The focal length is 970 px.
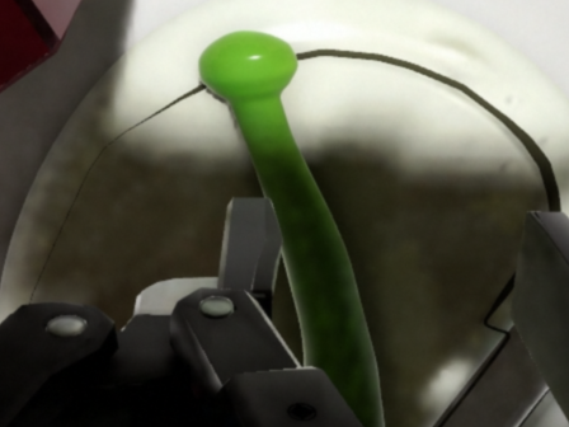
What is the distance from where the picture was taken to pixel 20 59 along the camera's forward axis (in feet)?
0.270

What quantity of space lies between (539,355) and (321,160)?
91 millimetres

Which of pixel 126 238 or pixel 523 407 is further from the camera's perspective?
pixel 523 407

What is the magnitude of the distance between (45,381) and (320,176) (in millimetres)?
140

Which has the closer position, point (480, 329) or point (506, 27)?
point (506, 27)

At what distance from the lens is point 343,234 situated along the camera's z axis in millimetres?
248

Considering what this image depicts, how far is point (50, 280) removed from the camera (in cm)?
24.8

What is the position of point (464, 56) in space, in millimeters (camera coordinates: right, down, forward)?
(43, -37, 231)

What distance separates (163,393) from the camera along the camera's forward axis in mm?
119

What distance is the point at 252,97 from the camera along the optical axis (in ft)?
0.706

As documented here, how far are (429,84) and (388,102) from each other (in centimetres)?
1.1

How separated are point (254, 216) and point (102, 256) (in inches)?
3.87

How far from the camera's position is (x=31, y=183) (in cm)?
24.4

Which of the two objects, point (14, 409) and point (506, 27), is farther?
point (506, 27)

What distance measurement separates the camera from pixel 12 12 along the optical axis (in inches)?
3.16

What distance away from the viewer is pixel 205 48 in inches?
8.50

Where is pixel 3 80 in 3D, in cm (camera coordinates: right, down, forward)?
(-2.4, -1.1, 8.3)
